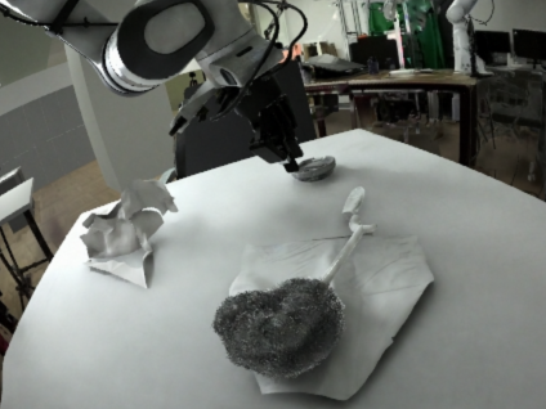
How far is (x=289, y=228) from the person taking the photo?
0.386 m

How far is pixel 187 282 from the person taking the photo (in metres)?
0.325

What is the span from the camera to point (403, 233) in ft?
1.046

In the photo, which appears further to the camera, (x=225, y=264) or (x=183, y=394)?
(x=225, y=264)

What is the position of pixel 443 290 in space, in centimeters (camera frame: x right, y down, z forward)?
(16.2, 8.4, 22.8)

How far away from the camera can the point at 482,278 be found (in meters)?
0.222

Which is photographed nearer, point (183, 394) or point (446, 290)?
point (183, 394)

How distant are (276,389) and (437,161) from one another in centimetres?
48.2

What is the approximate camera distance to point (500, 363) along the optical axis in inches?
5.65

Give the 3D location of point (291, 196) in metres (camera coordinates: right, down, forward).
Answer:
(0.031, -0.014, 0.470)

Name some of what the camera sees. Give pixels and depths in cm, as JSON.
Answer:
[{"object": "grey lid", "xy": [310, 175], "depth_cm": 48.9}]

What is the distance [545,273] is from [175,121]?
48.7 centimetres

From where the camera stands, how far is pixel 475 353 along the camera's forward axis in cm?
16.1

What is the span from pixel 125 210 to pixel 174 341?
0.226 m

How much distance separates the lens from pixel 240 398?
18.4 centimetres

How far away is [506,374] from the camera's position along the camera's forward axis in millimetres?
133

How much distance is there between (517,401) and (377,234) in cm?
24.7

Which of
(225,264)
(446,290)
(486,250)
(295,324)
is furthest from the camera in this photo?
(225,264)
